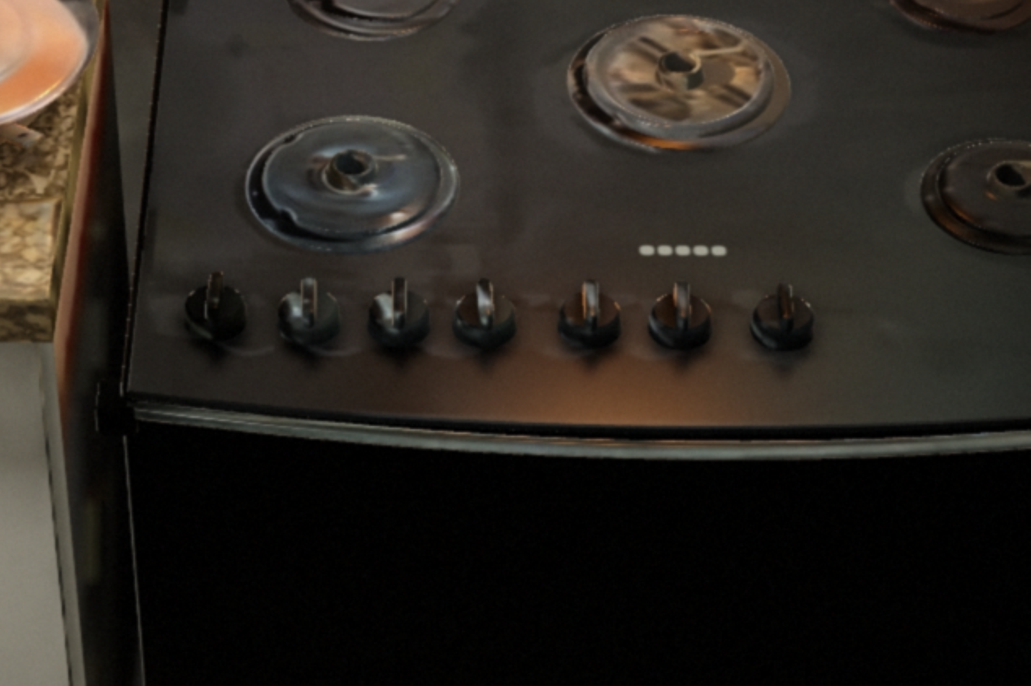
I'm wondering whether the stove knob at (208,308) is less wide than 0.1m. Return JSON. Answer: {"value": true}
